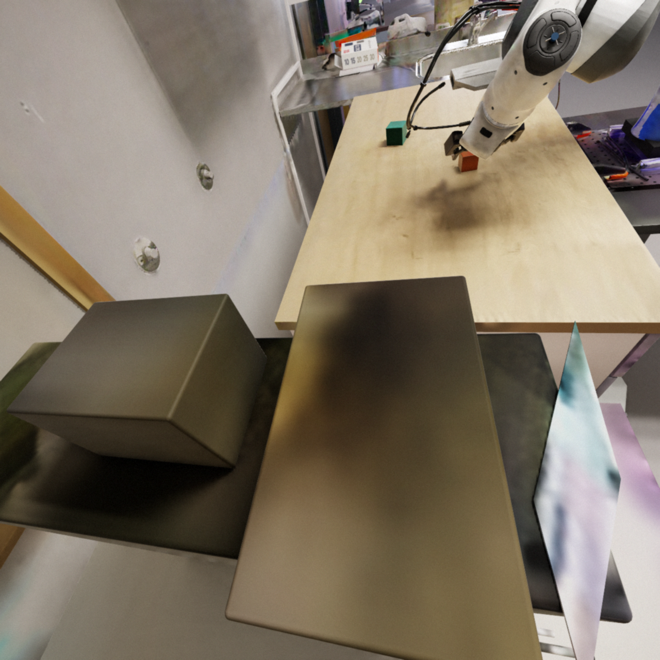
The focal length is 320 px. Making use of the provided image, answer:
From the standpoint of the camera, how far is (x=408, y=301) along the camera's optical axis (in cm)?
16.0

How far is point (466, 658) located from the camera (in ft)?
0.26

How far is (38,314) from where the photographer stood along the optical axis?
1.695 feet

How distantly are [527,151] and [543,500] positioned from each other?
94.3 cm

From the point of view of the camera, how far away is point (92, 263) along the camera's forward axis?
2.020 ft

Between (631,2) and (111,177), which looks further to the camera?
(111,177)

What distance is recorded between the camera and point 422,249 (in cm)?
67.1

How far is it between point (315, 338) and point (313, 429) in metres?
0.05

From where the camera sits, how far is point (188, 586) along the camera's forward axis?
20.21 inches

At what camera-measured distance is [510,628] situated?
0.08 metres

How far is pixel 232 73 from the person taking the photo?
44.70 inches

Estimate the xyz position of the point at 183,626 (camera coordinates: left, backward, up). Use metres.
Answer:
(0.220, -0.482, -0.444)

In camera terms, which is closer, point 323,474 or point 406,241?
point 323,474

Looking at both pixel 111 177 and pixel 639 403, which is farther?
pixel 639 403

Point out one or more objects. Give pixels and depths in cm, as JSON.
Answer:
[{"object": "dark box", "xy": [435, 565], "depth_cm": 9.3}, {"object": "green cube", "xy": [397, 138], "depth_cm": 97.6}]

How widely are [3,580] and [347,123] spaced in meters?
1.45

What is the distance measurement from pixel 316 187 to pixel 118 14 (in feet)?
5.08

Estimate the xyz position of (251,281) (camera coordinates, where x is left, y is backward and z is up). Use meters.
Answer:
(0.303, -1.241, 0.188)
